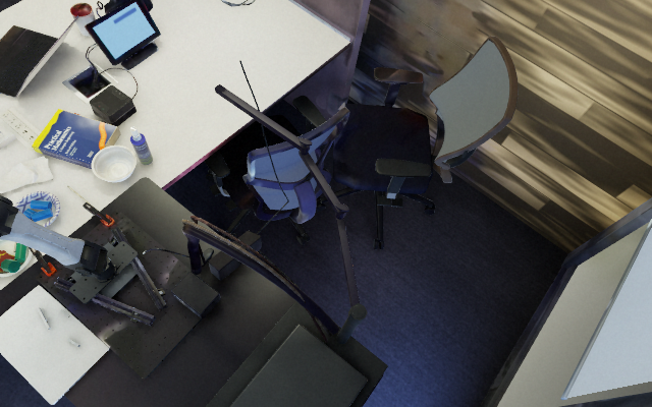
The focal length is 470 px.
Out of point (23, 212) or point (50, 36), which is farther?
point (50, 36)

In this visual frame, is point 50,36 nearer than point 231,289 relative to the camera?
No

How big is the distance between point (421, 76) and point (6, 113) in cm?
176.4

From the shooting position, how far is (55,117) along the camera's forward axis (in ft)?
5.814

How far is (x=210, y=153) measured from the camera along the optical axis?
1845mm

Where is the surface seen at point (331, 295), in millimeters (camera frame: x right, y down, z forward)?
(29, 471, 2386)

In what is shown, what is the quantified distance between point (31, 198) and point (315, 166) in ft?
3.552

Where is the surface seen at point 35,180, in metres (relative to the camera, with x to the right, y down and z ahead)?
(-1.047, -0.083, 1.682)

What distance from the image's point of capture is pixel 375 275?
2.465 m

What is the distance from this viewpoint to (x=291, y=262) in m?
2.449

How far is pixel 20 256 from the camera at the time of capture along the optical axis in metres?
1.523

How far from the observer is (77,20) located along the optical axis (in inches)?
77.62

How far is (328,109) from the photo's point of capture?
8.899 feet

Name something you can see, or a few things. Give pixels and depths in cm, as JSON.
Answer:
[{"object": "white rectangular slab", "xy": [42, 354], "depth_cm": 127.6}, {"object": "white paper napkin", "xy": [24, 175], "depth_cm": 167.7}, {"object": "white bowl", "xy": [123, 162], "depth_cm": 176.0}, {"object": "black tablet", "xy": [130, 43], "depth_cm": 194.6}, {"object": "patterned paper bowl", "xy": [20, 205], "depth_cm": 161.2}, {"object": "chair", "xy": [362, 148], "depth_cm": 224.1}]

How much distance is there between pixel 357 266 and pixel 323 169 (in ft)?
1.911

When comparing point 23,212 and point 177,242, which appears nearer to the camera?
point 177,242

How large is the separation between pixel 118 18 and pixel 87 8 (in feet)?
0.768

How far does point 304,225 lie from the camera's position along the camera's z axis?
2.559 metres
